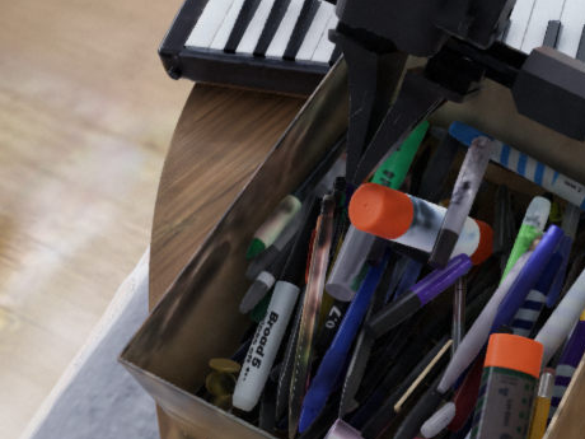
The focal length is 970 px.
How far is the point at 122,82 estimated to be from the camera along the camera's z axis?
2075 mm

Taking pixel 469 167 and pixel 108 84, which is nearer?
pixel 469 167

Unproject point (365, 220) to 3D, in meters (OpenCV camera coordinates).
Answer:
(0.038, 0.001, 0.498)

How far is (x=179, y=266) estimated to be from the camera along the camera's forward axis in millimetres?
621

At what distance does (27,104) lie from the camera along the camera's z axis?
82.34 inches

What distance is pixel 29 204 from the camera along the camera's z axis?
1940mm

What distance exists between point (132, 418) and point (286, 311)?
63.5 cm

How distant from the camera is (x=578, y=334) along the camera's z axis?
0.475 metres

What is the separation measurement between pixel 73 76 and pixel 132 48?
14.2 cm

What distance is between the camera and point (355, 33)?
0.460 meters

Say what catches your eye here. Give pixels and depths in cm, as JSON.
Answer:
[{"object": "glue stick", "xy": [384, 215], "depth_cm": 49.2}, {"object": "pens", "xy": [558, 322], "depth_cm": 47.3}]

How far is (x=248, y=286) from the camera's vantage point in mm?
551

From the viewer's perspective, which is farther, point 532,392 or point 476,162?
point 476,162

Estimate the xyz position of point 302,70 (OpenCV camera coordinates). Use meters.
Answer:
(0.006, -0.098, 0.640)

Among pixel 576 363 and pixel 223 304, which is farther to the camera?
pixel 223 304

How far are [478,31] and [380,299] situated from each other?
184mm

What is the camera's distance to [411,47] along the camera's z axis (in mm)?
396

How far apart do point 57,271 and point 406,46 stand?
60.23 inches
